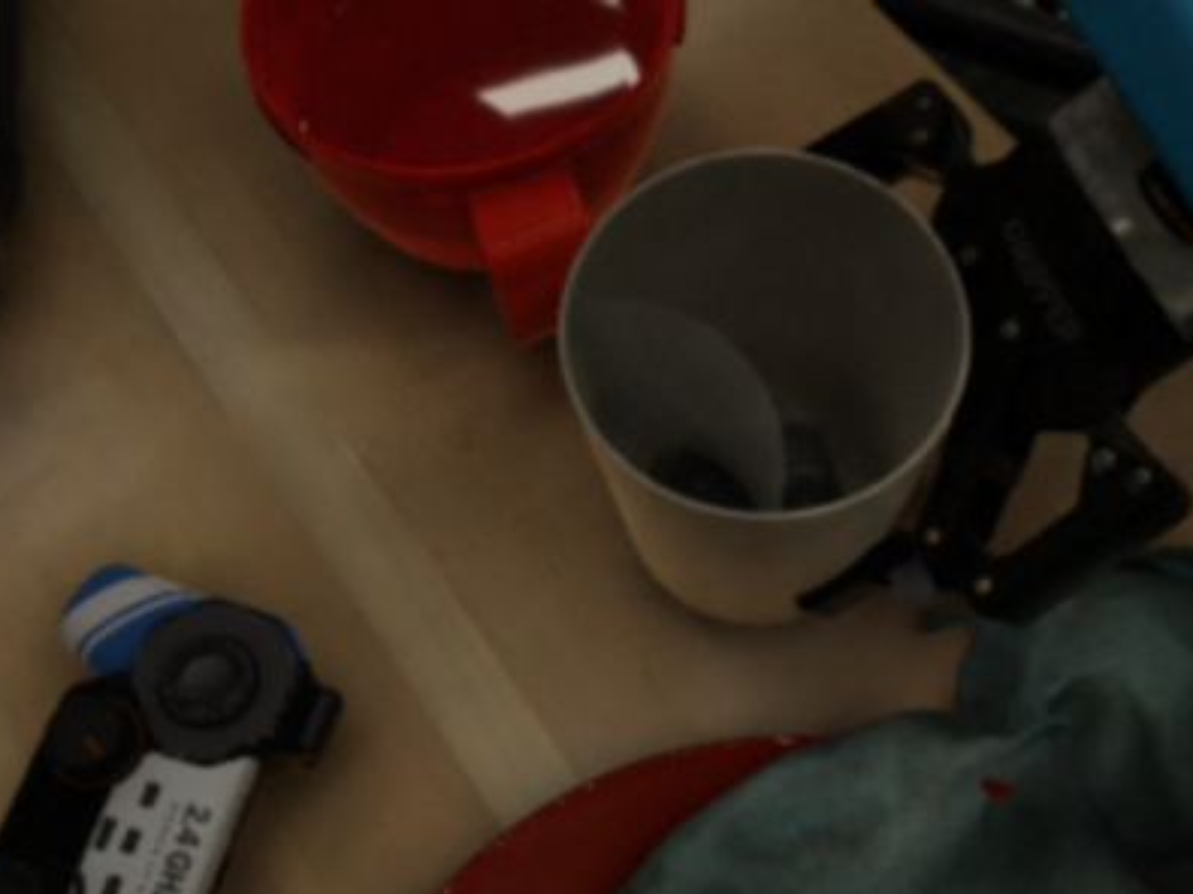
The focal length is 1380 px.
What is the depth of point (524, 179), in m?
0.414
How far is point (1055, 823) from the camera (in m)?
0.367
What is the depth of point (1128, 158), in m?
0.327
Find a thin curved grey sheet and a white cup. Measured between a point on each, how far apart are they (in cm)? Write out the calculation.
Thin curved grey sheet: at (678, 403), depth ~ 37.4 cm
White cup: at (819, 282), depth ~ 38.6 cm
Gap in the image plane ~ 5.2 cm
Depth gap = 38.6 - 37.4 = 1.2 cm
Straight-line distance = sqrt(gap in the image plane**2 + depth gap**2) = sqrt(5.2**2 + 1.2**2) = 5.3 cm
